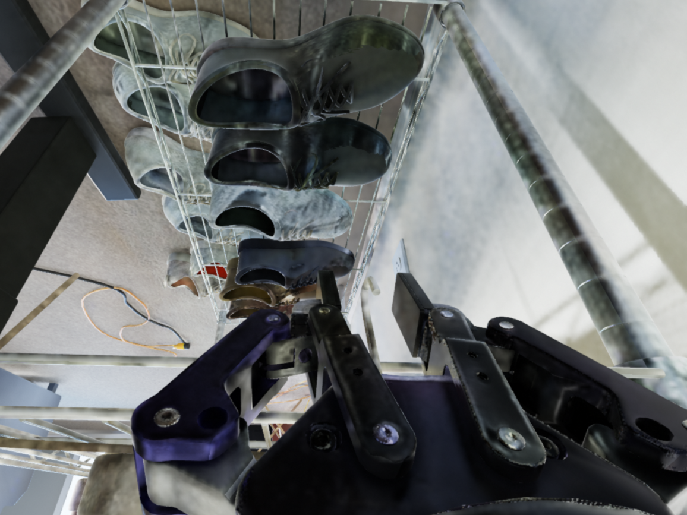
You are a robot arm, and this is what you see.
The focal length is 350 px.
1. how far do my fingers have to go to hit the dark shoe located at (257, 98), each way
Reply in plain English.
3.5 inches left, 4.5 inches up and 13.2 inches forward in the gripper frame.
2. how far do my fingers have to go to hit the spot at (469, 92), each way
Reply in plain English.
6.7 inches right, 4.6 inches up and 11.4 inches forward in the gripper frame.
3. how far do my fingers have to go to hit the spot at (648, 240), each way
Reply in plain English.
6.6 inches right, 0.6 inches up and 1.2 inches forward in the gripper frame.
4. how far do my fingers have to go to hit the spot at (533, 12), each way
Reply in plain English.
6.7 inches right, 6.8 inches up and 7.4 inches forward in the gripper frame.
